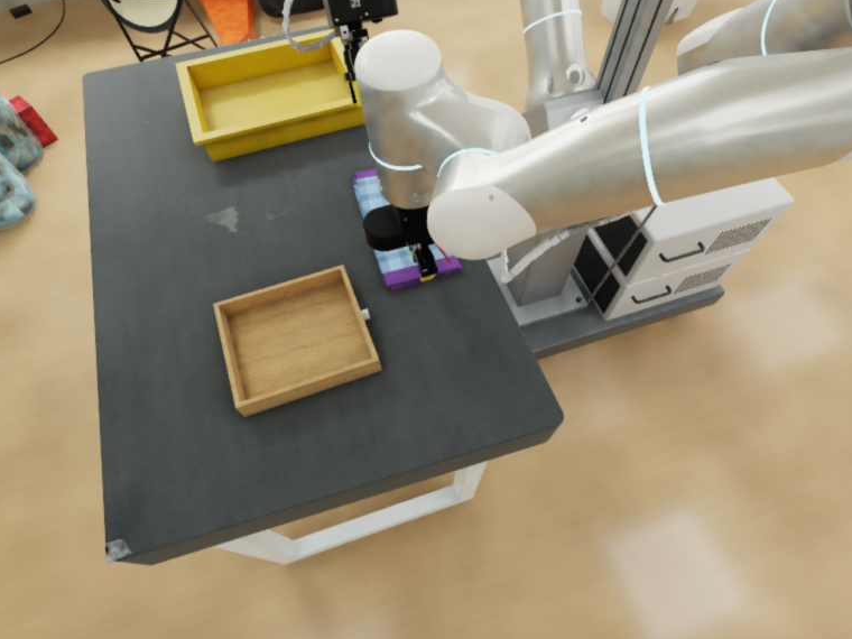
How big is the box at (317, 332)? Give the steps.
Real span ≈ 24.8 cm
Opposite edges: (225, 361), (369, 317)
Apparent span = √((369 − 225)² + (361 − 317)²) = 151 px
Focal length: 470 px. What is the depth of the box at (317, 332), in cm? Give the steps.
Distance = focal length × real span / apparent span = 470 × 24.8 / 151 = 77.2 cm
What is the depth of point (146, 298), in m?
0.86
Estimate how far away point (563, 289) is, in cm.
157.1
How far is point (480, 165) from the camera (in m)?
0.49
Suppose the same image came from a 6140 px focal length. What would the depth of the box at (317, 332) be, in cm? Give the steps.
Distance = focal length × real span / apparent span = 6140 × 24.8 / 151 = 1008.4 cm
